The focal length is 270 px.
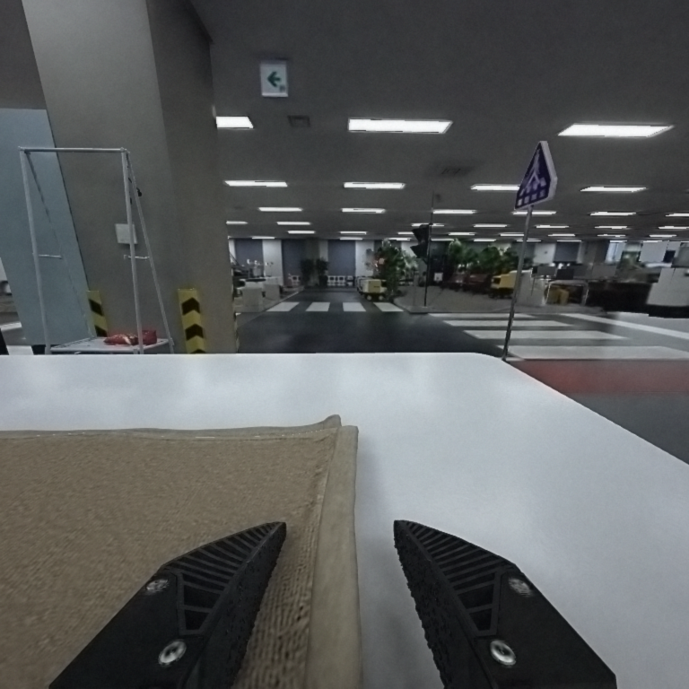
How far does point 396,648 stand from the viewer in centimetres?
10.2

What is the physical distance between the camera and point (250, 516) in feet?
0.470

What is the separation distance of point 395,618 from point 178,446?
17.8 centimetres

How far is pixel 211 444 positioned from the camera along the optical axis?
207mm

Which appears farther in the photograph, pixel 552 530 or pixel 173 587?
pixel 552 530

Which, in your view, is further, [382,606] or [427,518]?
[427,518]

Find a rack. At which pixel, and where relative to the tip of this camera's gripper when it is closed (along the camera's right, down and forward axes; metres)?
(135, 279), offset (-1.195, -0.462, 1.415)

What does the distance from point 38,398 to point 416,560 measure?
40.9 cm

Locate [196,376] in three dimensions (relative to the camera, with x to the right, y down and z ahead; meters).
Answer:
(-0.195, 0.042, 0.356)

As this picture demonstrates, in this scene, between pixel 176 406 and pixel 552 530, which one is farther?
pixel 176 406

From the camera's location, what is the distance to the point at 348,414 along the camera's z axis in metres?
0.266

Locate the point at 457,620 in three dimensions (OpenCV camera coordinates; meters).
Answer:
(0.029, 0.070, 0.069)

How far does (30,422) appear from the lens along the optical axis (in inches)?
9.78

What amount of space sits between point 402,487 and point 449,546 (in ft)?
0.266

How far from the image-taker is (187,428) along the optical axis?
9.49 inches

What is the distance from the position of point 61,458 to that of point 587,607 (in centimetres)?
31.0

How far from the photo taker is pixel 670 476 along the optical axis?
18.7cm

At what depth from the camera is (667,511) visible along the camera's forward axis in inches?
6.30
